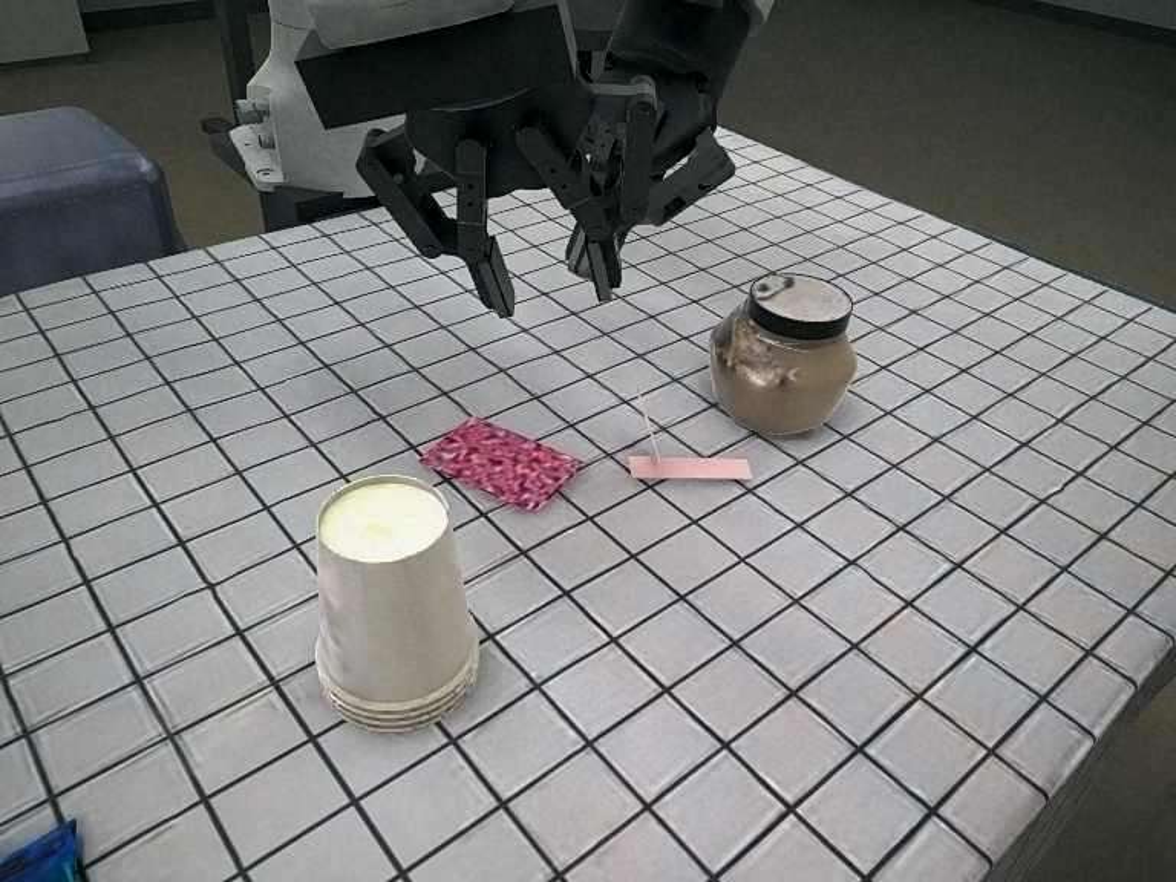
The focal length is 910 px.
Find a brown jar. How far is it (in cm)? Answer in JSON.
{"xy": [743, 369], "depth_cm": 56.5}
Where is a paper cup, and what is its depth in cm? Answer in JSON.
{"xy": [411, 726], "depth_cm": 39.9}
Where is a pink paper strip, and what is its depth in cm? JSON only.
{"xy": [694, 469], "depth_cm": 55.5}
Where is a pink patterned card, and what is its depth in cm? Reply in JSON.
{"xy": [455, 455], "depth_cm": 55.2}
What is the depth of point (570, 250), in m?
0.55
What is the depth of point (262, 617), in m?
0.45
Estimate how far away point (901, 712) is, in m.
0.42
